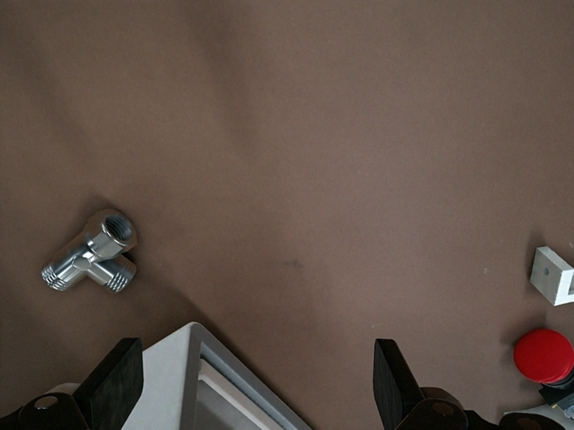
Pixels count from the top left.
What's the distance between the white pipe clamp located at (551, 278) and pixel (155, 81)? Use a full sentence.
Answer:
The direct distance between the white pipe clamp located at (551, 278) and pixel (155, 81) works out to 10.5 inches.
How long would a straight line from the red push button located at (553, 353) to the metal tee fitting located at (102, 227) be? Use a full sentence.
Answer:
The segment joining the red push button located at (553, 353) and the metal tee fitting located at (102, 227) has a length of 12.0 inches.
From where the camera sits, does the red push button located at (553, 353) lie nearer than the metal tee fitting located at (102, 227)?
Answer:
no
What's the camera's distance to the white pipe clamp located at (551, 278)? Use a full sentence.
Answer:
The white pipe clamp located at (551, 278) sits 10.7 inches from the camera.
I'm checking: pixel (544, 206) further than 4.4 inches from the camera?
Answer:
yes
